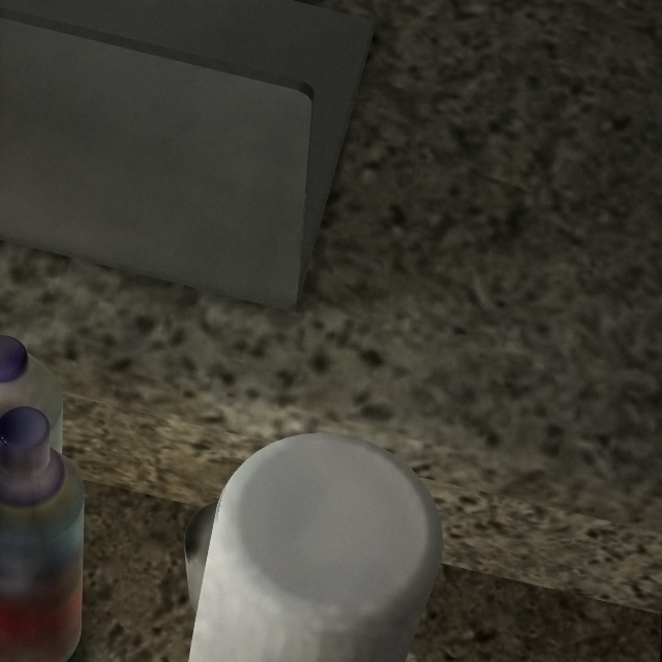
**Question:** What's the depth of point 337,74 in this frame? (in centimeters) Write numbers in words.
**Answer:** One hundred one centimetres.

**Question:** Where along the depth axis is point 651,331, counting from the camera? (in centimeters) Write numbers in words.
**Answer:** Ninety-four centimetres.

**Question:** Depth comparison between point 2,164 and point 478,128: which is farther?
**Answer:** Point 478,128.

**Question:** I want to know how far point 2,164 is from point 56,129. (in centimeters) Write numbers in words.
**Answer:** Five centimetres.

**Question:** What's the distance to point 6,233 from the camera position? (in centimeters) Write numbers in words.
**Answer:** Ninety-one centimetres.

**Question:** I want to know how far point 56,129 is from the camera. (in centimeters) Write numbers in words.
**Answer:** Eighty centimetres.

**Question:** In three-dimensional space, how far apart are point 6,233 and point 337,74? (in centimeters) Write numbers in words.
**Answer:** Twenty-two centimetres.

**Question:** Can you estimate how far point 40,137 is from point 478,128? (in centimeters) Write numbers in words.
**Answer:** Thirty centimetres.

